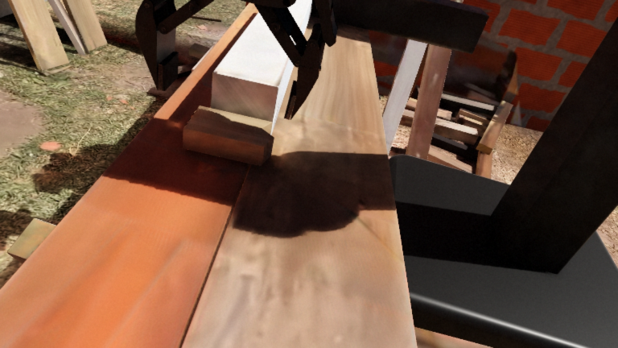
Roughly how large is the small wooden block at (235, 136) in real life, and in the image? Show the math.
Physical size ≈ 7.0 cm
Opposite edges: (185, 125), (272, 145)
Size in pixels = √((272 - 185)² + (145 - 125)²) = 89 px
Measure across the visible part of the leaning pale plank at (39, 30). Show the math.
Physical size ≈ 13.4 cm
Opposite edges: (24, 37), (53, 25)
Size in pixels = √((53 - 24)² + (37 - 25)²) = 31 px
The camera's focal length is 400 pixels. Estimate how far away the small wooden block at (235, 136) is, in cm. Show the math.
Depth = focal length · physical size / size in pixels = 400 · 7.0 / 89 = 31.5 cm
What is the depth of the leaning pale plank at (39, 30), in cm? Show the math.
Depth = focal length · physical size / size in pixels = 400 · 13.4 / 31 = 172.9 cm
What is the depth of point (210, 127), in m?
0.320
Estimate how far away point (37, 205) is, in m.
1.134
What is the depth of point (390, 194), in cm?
33.4
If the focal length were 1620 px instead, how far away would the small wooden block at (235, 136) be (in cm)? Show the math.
Depth = focal length · physical size / size in pixels = 1620 · 7.0 / 89 = 127.4 cm
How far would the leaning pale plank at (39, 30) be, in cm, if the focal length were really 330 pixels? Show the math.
Depth = focal length · physical size / size in pixels = 330 · 13.4 / 31 = 142.6 cm
